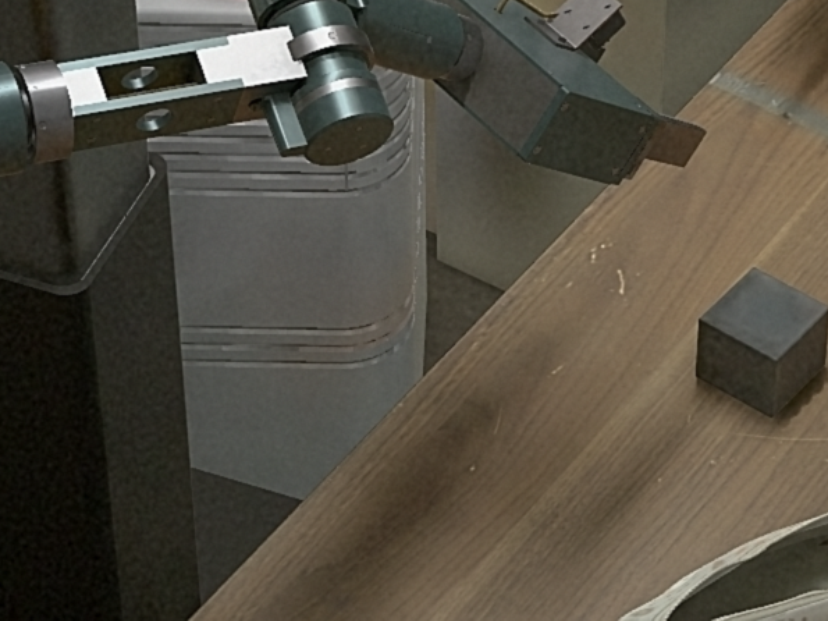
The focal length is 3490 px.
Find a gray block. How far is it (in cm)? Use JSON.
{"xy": [745, 351], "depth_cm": 198.9}
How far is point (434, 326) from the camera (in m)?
3.29
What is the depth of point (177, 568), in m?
2.46
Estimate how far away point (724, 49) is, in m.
3.13
